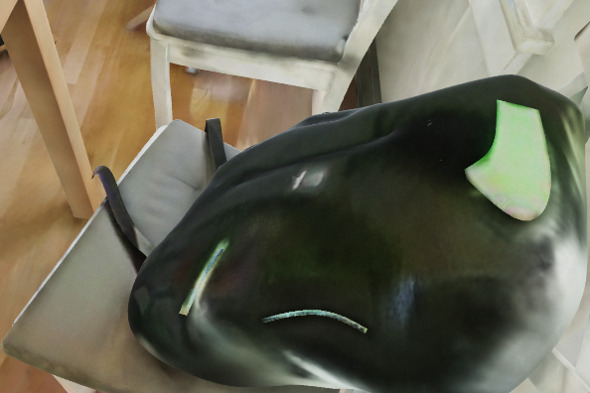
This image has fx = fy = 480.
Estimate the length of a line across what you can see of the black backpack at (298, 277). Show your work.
True size ≈ 42.0 cm
Edges: (128, 303), (587, 234)
Size in pixels = √((587 − 128)² + (303 − 234)²) = 464 px
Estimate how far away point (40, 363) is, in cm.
56.6
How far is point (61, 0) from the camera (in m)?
1.595
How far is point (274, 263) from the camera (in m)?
0.431
